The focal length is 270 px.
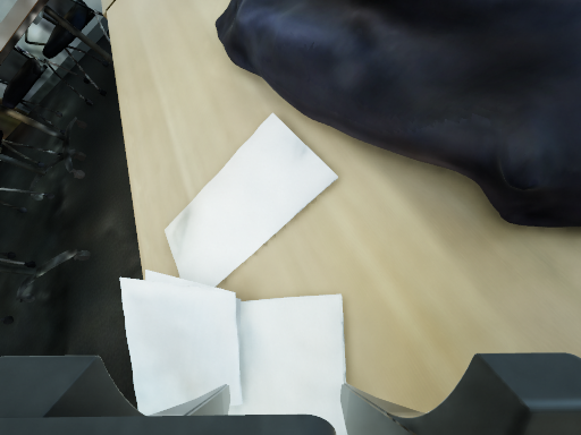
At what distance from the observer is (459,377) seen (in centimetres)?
16.4

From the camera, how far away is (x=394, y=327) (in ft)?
0.62

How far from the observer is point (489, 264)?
0.17 metres

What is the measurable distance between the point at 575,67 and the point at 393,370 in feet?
0.65

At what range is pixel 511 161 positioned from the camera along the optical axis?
0.13 meters

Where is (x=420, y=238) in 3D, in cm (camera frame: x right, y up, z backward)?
(9.5, -1.5, -19.9)

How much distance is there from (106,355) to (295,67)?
174.3 centimetres

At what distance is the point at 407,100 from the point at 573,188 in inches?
4.21

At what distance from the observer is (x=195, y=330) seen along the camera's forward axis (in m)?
0.23

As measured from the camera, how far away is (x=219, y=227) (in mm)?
289

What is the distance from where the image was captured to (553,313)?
0.504ft

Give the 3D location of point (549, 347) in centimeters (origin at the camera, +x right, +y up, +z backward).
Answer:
(14.4, -7.2, -15.0)

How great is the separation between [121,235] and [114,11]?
1303mm

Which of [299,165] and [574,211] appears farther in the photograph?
[299,165]

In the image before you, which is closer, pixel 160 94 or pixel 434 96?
pixel 434 96

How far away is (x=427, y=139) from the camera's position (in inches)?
7.20

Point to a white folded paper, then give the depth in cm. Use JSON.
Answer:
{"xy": [263, 187], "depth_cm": 27.6}

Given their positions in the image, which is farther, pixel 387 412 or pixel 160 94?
pixel 160 94
